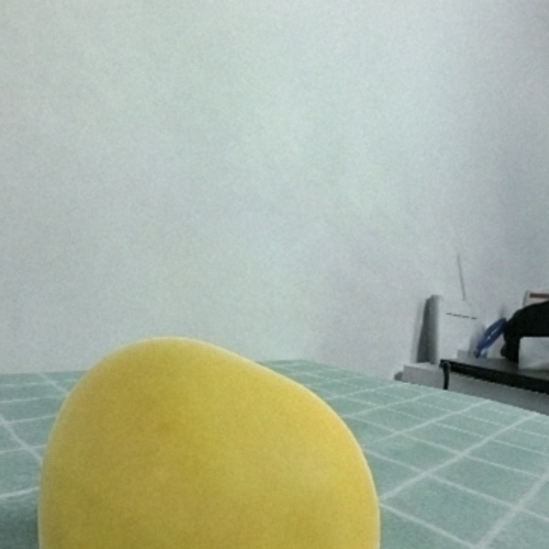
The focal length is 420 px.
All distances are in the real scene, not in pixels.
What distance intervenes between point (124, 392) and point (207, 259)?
1.220 feet

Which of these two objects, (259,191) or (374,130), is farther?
(374,130)

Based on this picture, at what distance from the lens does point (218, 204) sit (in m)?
0.445

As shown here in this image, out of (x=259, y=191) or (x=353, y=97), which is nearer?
(x=259, y=191)

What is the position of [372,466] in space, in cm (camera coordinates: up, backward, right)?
(-9.7, -19.1, 4.8)

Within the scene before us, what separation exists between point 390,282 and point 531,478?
0.522 meters

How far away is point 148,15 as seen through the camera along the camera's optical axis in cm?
39.1

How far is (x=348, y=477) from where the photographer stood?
0.205 ft

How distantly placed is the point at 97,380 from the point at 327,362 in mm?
539

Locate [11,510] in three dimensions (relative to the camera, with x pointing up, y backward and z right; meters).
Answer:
(-0.078, -0.121, -0.086)

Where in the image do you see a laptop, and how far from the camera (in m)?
[539, 380], 0.577 m

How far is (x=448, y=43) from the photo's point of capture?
79.2 cm

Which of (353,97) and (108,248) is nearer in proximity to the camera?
(108,248)

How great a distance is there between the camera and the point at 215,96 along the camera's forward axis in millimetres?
441

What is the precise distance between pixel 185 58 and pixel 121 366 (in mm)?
402

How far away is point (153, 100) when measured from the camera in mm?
393

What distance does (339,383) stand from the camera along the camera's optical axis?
1.281ft

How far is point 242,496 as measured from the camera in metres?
0.052
